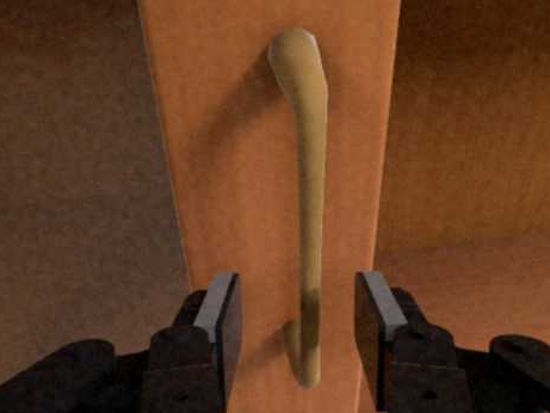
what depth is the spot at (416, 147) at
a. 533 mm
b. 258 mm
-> a. 533 mm
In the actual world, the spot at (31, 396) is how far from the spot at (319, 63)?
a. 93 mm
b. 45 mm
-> a. 93 mm
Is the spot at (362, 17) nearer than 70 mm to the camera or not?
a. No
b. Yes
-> a. No
